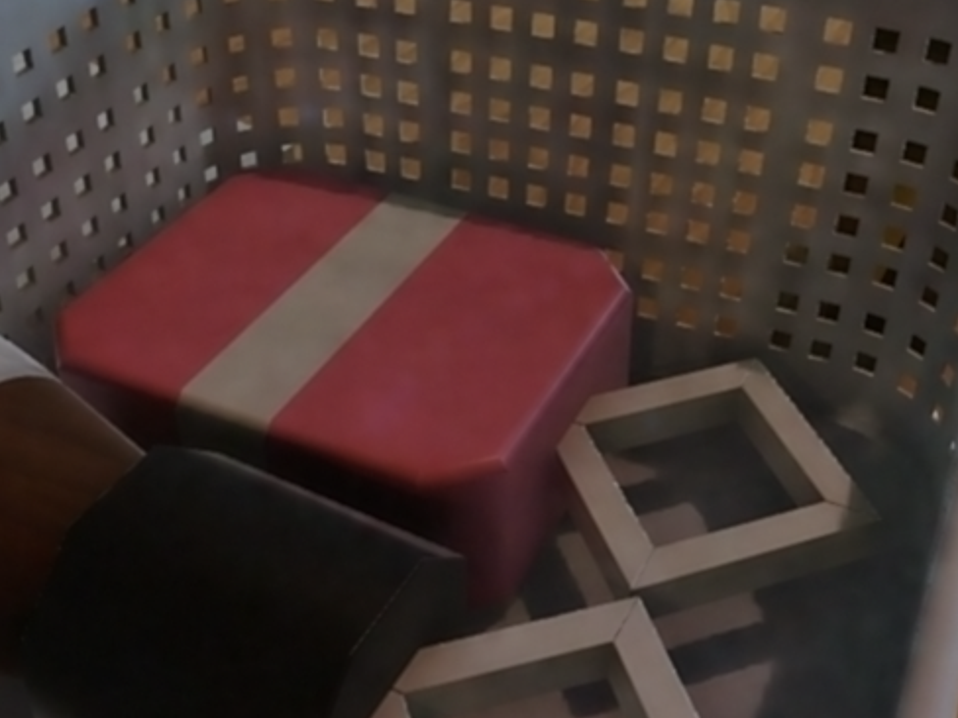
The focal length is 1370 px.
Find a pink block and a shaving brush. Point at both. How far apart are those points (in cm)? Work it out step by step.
Pink block: at (271, 344), depth ≈ 13.5 cm
Shaving brush: at (187, 571), depth ≈ 10.3 cm
Difference across the image ≈ 1.5 cm
Depth difference = 13.5 − 10.3 = 3.2 cm
Total distance = √(difference across the image² + depth difference²) = √(1.5² + 3.2²) = 3.5 cm
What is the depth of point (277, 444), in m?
0.125
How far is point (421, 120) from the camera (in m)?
0.163
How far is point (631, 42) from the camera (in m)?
0.245
